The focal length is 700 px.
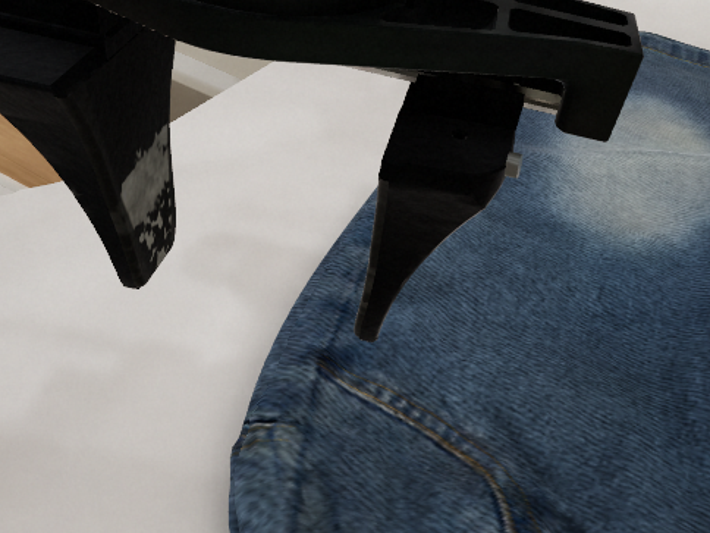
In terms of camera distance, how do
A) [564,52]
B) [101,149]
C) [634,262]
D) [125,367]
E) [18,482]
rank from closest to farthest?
[564,52] → [101,149] → [18,482] → [125,367] → [634,262]

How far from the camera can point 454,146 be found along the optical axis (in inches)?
5.28

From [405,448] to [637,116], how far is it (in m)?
0.29

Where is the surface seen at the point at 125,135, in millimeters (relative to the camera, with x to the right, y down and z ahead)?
(-52, -30, 165)

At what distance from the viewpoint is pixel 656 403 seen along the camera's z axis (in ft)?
0.79

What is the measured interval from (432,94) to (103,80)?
6.8 cm

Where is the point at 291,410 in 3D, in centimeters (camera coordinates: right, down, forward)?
(-2.0, 4.6, 22.6)

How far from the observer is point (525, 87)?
140 millimetres

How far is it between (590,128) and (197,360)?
0.17 metres

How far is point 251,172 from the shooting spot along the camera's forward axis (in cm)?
34.3

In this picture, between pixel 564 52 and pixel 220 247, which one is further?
pixel 220 247

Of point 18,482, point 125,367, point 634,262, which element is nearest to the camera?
point 18,482

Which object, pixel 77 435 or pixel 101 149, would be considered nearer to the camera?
pixel 101 149

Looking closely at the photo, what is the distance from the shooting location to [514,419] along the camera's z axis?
0.24 metres

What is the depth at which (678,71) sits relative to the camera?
1.527ft

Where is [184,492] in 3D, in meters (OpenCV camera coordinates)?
(-0.052, 0.070, 0.220)

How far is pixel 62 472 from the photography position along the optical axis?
0.22 metres

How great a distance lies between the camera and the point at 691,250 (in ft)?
1.02

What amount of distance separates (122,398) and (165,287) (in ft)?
0.18

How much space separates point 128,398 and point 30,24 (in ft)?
0.44

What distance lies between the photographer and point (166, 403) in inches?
9.58

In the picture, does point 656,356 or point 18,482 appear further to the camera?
point 656,356

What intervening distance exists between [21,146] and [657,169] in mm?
1497
